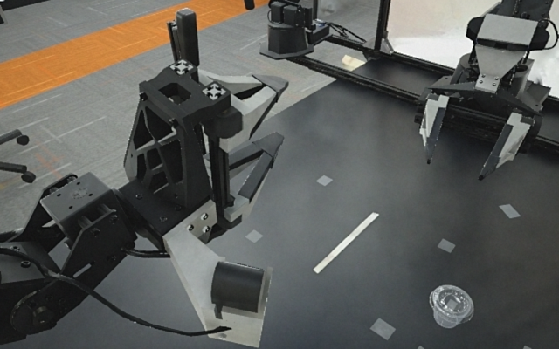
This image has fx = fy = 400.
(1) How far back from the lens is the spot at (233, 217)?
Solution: 32cm.
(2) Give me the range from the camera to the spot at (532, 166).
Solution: 71cm.
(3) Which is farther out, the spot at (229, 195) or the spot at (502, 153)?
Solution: The spot at (502, 153).
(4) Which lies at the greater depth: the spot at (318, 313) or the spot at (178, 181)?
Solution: The spot at (318, 313).
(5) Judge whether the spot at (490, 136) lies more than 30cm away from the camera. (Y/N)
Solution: Y.
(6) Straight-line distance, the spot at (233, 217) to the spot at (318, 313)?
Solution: 23cm.
